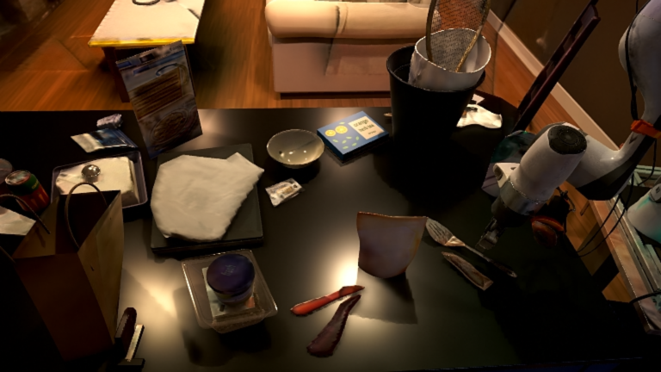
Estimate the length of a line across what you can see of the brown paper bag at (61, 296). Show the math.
Real size ≈ 31.4 cm
Edge pixels: (61, 194), (61, 357)
Size in the image = 357 - 194 = 163 px
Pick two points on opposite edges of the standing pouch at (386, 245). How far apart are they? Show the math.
Real size ≈ 12.9 cm
Edge pixels: (359, 244), (418, 248)
Size in the image = √((418 - 359)² + (248 - 244)²) = 59 px
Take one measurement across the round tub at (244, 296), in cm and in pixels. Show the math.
Real size ≈ 7.3 cm
Edge pixels: (218, 299), (253, 290)
Size in the image = √((253 - 218)² + (299 - 290)²) = 36 px
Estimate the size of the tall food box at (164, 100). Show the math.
Real size ≈ 30.9 cm
Edge pixels: (147, 50), (180, 145)
Size in the image = √((180 - 147)² + (145 - 50)²) = 101 px
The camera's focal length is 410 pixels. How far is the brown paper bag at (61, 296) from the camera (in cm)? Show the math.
Depth = focal length × real size / size in the image = 410 × 31.4 / 163 = 79.0 cm
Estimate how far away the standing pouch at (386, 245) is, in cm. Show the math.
Depth = focal length × real size / size in the image = 410 × 12.9 / 59 = 89.6 cm
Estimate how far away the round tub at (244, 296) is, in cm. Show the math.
Depth = focal length × real size / size in the image = 410 × 7.3 / 36 = 83.1 cm
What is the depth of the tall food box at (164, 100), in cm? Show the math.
Depth = focal length × real size / size in the image = 410 × 30.9 / 101 = 125.4 cm
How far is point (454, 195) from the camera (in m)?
1.188
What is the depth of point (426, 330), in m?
0.886
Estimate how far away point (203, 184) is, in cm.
110.4
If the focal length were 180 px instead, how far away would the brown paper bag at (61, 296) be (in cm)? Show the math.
Depth = focal length × real size / size in the image = 180 × 31.4 / 163 = 34.7 cm
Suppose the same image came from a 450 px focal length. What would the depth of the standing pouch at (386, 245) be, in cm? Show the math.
Depth = focal length × real size / size in the image = 450 × 12.9 / 59 = 98.4 cm
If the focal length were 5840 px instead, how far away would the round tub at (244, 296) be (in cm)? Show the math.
Depth = focal length × real size / size in the image = 5840 × 7.3 / 36 = 1184.2 cm
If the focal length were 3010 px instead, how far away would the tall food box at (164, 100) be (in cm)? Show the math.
Depth = focal length × real size / size in the image = 3010 × 30.9 / 101 = 920.9 cm
